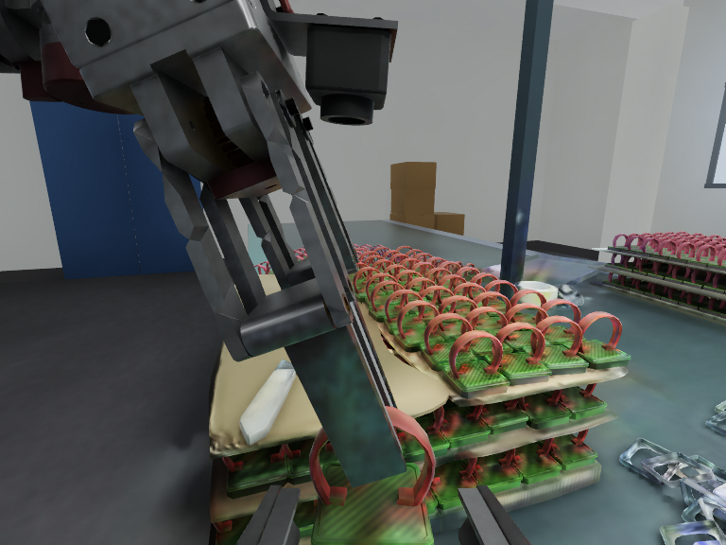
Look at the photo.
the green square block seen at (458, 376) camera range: 31.1 cm
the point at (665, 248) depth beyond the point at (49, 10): 96.4 cm
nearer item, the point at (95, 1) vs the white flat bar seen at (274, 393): the point at (95, 1)
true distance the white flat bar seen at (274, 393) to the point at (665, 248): 121.4 cm
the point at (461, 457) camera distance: 30.8 cm
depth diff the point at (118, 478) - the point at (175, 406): -43.8 cm
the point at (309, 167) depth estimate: 13.0 cm
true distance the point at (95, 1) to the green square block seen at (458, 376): 31.0 cm
